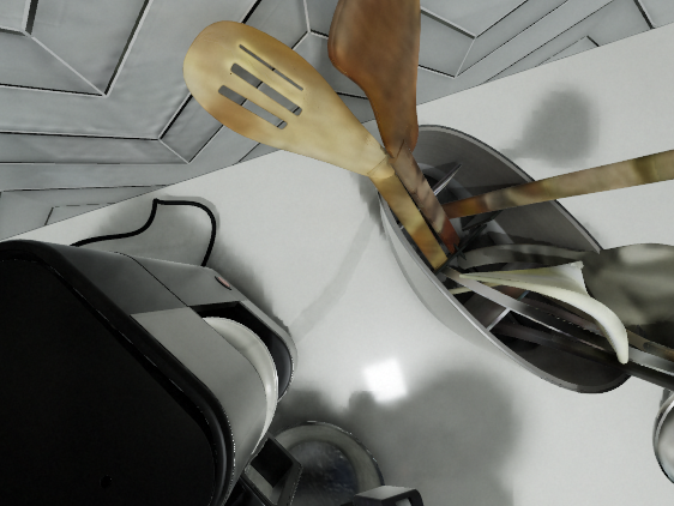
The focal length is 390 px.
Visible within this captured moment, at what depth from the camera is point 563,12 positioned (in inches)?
13.52

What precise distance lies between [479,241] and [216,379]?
0.32 m

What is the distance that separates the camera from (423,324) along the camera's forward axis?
42.4 centimetres

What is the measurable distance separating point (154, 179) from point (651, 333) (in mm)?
454

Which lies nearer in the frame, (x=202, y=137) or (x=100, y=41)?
(x=100, y=41)

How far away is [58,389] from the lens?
0.17 metres

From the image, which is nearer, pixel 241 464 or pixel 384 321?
pixel 241 464

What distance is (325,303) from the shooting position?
0.43m

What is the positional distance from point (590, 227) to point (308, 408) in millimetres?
352

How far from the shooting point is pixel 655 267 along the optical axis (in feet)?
0.87

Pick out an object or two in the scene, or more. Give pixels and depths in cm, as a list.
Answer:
- pale wooden spoon [209,66]: 20.1 cm
- cream utensil [540,279]: 25.6 cm

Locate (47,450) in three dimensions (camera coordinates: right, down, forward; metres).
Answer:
(-0.123, 0.081, 0.173)

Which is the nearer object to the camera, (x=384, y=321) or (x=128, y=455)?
(x=128, y=455)

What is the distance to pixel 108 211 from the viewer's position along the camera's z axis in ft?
1.45

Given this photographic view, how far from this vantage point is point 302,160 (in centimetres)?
44.2

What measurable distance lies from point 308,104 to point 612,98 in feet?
1.31

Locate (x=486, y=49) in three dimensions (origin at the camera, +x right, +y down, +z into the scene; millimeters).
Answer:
(143, -202, 366)

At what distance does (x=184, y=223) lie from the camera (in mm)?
439
